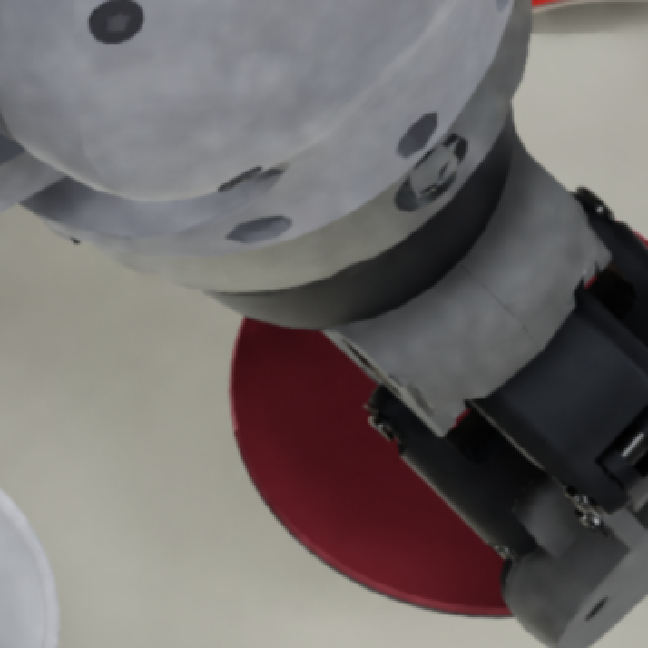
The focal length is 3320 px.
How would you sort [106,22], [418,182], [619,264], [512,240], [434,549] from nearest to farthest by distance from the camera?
[106,22] → [418,182] → [512,240] → [619,264] → [434,549]

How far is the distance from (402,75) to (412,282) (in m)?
0.088

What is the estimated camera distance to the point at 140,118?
13.39 inches

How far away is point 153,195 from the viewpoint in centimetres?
35.8

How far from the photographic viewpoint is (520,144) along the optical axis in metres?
0.481

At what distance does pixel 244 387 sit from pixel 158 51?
0.860 ft

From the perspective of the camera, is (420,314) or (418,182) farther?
(420,314)

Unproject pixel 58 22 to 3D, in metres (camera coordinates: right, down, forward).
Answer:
(-0.026, -0.030, 0.328)

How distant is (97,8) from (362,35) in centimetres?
3.8

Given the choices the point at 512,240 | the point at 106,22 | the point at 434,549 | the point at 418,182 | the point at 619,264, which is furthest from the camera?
the point at 434,549

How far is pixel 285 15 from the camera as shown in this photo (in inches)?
13.36

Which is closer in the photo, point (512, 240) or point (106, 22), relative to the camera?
point (106, 22)

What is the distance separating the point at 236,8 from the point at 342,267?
109 millimetres

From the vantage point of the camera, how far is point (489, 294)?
1.562 feet

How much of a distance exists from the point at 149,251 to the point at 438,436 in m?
0.106

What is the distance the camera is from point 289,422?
58.8cm

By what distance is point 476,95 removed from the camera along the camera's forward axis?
427 millimetres

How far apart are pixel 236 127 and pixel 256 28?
0.016 m

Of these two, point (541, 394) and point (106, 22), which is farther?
point (541, 394)

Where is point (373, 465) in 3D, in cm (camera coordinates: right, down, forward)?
(0.9, 2.5, 58.3)

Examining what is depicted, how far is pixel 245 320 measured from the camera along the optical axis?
1.969ft

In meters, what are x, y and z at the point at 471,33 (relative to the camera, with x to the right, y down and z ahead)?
(0.018, -0.035, 0.406)

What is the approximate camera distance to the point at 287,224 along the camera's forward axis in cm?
41.3
